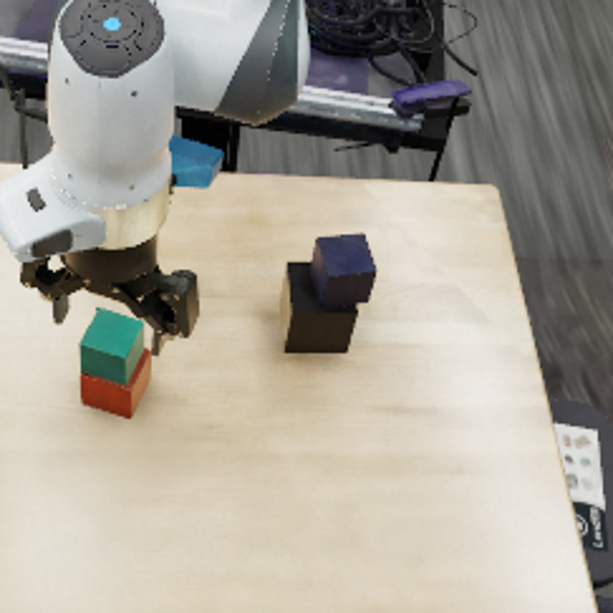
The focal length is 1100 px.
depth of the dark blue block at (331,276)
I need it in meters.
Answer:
About 1.036 metres.
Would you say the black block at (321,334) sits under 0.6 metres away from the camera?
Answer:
No.
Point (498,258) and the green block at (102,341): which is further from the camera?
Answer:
Point (498,258).
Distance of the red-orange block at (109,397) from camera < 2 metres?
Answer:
Yes.
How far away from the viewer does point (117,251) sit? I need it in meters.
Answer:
About 0.844 metres.
